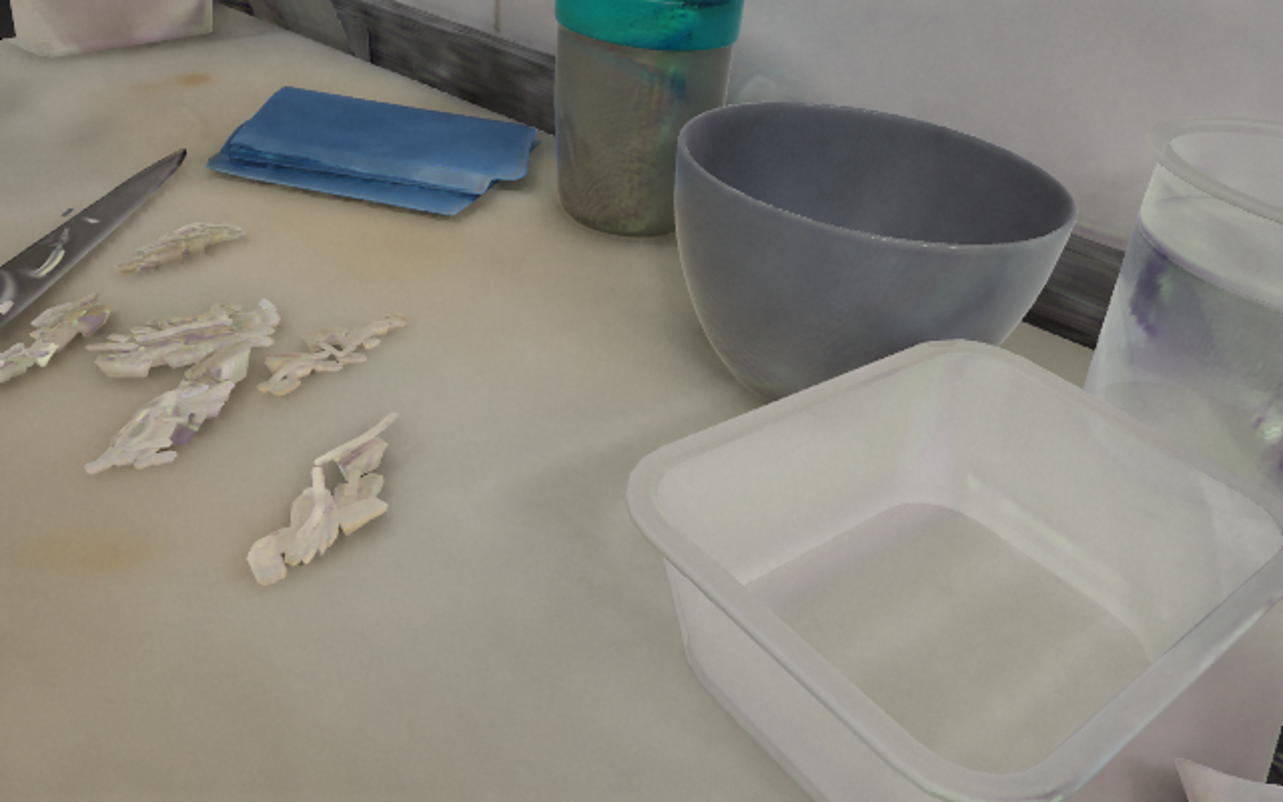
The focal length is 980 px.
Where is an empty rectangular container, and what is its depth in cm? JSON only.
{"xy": [895, 558], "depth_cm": 30.7}
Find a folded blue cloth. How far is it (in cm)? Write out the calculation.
Position in the image: (379, 139)
Endpoints: (234, 129), (524, 176)
Apparent size = sqrt((524 - 234)^2 + (176 - 129)^2) = 294 px
Actual size ≈ 14.9 cm
Depth = focal length * actual size / apparent size = 980 * 14.9 / 294 = 49.7 cm
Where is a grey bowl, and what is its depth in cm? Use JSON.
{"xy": [848, 239], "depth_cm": 29.7}
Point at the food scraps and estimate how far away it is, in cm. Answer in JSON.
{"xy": [305, 540], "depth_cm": 28.0}
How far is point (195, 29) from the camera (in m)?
0.681
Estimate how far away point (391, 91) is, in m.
0.631
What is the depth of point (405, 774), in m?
0.228
